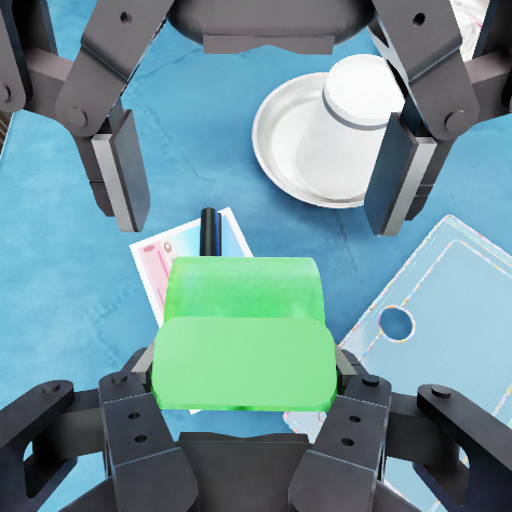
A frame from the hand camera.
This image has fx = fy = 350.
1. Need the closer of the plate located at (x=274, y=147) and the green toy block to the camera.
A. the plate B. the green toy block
B
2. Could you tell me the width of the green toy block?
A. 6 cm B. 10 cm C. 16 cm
A
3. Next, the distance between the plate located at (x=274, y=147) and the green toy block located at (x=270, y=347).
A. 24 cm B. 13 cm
A
